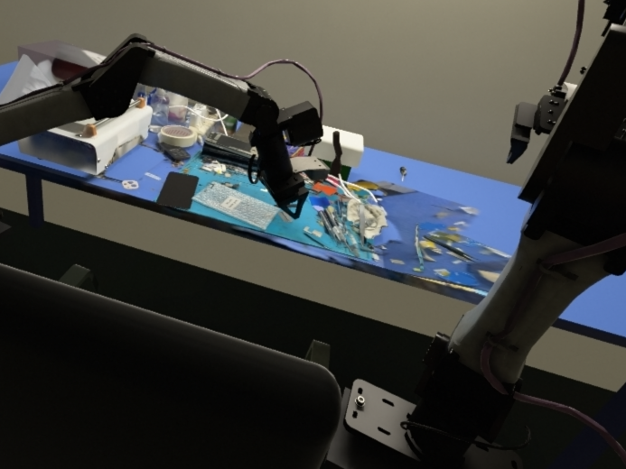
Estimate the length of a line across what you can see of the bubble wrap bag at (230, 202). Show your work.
Physical size: about 17.3 cm
Opposite edges: (201, 190), (272, 219)
Size in the image = sqrt((272 - 201)^2 + (219 - 190)^2) = 77 px
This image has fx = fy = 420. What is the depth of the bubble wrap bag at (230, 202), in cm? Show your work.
Distance = focal length * physical size / size in the image = 420 * 17.3 / 77 = 94.4 cm
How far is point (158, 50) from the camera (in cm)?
66.1
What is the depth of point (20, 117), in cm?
64.5
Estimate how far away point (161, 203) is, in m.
0.87
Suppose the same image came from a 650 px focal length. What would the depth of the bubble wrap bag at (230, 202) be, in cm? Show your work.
Distance = focal length * physical size / size in the image = 650 * 17.3 / 77 = 146.0 cm
